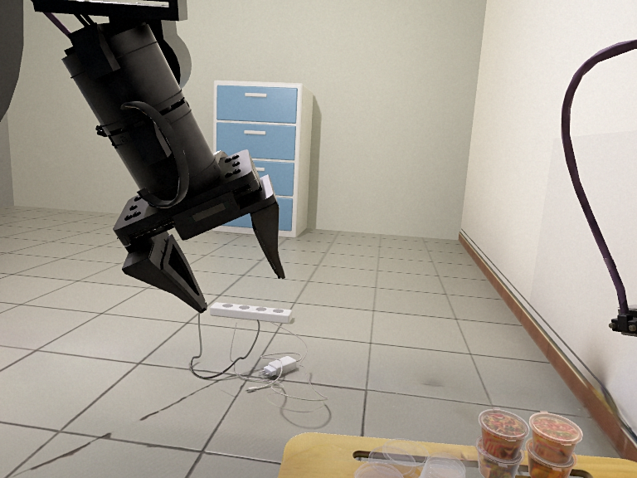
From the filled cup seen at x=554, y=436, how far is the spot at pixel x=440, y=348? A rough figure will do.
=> The estimated distance from the spot at pixel x=440, y=348 to the filled cup seen at x=554, y=436 is 92 centimetres.
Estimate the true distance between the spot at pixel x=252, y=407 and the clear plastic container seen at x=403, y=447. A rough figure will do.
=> A string stretched from the spot at pixel x=252, y=407 to the clear plastic container seen at x=403, y=447 would measure 57 centimetres.
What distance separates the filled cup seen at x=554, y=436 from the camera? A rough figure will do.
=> The distance between the camera and the filled cup seen at x=554, y=436 comes out to 50 centimetres.
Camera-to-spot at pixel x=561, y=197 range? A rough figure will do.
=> Seen from the camera, the spot at pixel x=561, y=197 lies at a depth of 140 centimetres.
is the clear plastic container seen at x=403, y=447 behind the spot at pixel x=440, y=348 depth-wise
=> No.
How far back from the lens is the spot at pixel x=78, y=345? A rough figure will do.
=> The range from the camera to the spot at pixel x=78, y=345 is 130 centimetres.
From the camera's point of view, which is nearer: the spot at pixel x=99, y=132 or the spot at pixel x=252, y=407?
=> Between the spot at pixel x=99, y=132 and the spot at pixel x=252, y=407, the one that comes first in depth is the spot at pixel x=99, y=132.
